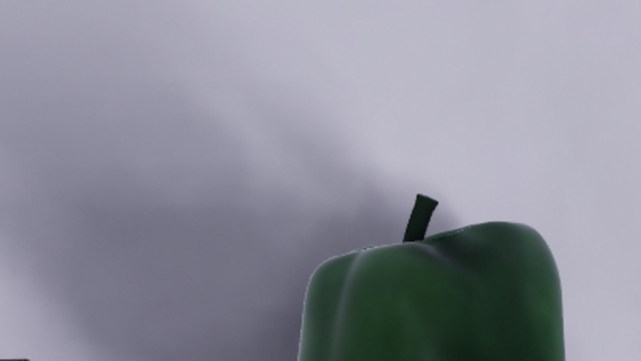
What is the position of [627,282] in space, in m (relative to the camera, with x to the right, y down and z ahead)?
(0.126, 0.042, 0.215)

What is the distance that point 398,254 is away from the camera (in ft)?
0.395

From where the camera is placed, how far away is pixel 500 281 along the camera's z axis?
12.1 cm

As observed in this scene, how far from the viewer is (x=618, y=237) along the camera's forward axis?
0.217m

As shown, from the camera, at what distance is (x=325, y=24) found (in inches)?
7.80

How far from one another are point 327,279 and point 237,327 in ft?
0.164

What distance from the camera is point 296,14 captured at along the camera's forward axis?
0.196 meters

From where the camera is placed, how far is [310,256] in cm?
18.4

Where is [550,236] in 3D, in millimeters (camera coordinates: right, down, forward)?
(89, 21, 208)

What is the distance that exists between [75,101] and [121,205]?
0.029 m

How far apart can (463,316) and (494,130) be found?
4.48 inches

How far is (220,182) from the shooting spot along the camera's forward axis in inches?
7.13

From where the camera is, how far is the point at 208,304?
6.85 inches

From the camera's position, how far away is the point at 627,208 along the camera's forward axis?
220 mm

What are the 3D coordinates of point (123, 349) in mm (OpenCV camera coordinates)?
(-51, 47, 167)
